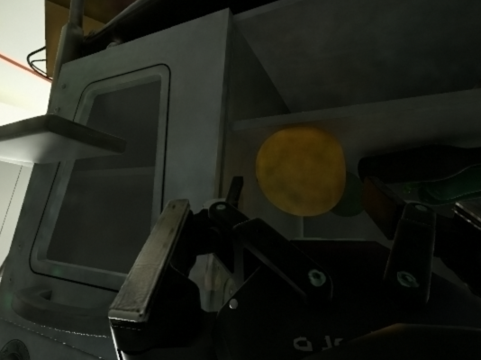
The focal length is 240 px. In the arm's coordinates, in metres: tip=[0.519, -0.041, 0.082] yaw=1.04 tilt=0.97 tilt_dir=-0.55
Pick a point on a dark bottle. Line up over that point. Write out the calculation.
Dark bottle: at (436, 158)
Going straight down, the gripper lands at: (299, 126)
Gap right in the image ≈ 0.110 m
Gap up in the image ≈ -0.018 m
Image right, in the arm's axes = (cos(yaw), sin(yaw)) = (cos(1.04), sin(1.04)) = (0.506, 0.862)
Image up, in the arm's axes = (-sin(yaw), cos(yaw)) = (-0.862, 0.506)
Move = gap right · image right + gap up · image up = 0.110 · (0.506, 0.862) + (-0.018) · (-0.862, 0.506) = (0.071, 0.086) m
Goal = tip + move = (0.519, -0.041) + (0.071, 0.086) = (0.590, 0.045) m
Distance to move = √(0.071² + 0.086²) = 0.112 m
Lined up before the move (within 0.02 m)? 0.112 ≥ 0.02, so no
